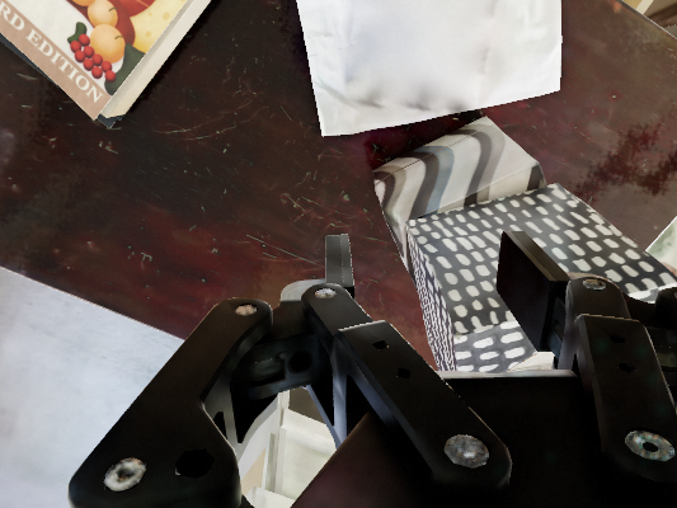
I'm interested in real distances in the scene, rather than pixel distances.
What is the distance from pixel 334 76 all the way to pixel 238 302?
36.0 centimetres

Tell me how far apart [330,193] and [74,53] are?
0.779ft

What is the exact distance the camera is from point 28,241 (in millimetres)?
506

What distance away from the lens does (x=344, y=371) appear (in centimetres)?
9.8

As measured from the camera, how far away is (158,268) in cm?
52.5

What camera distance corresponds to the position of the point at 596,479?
74 millimetres

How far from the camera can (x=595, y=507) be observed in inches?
2.76

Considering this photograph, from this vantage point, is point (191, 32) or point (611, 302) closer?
point (611, 302)

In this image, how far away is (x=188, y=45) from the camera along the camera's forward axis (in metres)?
0.430

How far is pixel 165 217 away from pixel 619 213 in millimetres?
445

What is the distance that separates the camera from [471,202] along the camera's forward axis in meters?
0.360

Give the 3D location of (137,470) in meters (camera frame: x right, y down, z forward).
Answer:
(-0.029, 0.031, 0.074)

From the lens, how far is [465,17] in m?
0.427

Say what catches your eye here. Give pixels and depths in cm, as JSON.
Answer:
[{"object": "striped tissue box", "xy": [446, 179], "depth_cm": 39.0}]

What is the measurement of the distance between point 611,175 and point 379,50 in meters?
0.253

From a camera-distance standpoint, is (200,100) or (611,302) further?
(200,100)

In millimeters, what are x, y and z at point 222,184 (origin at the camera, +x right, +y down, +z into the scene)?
(-109, -65, 487)

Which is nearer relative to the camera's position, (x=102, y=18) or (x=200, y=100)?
(x=102, y=18)
